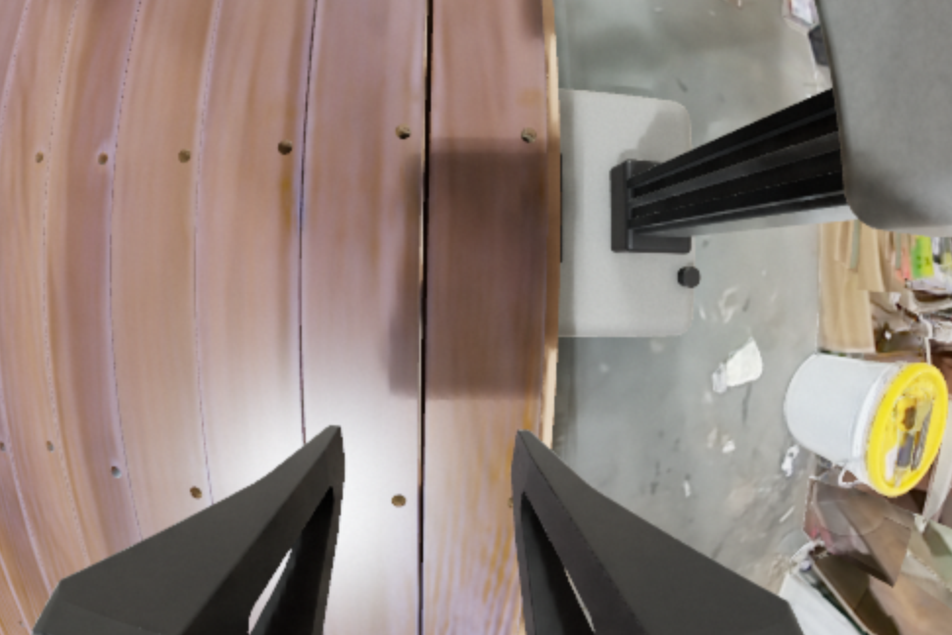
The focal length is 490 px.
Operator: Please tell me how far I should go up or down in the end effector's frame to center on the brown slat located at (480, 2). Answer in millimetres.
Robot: Move the gripper 111 mm up.
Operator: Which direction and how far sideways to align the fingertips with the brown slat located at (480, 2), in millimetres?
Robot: Roughly 17 mm to the right.
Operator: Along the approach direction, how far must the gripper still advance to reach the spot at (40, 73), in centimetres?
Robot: Estimated 9 cm.
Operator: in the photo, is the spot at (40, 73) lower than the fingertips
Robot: No.
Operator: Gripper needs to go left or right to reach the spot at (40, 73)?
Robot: Left, judging by the image.
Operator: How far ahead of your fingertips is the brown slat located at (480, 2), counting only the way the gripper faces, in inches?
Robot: About 4 in, forward only.
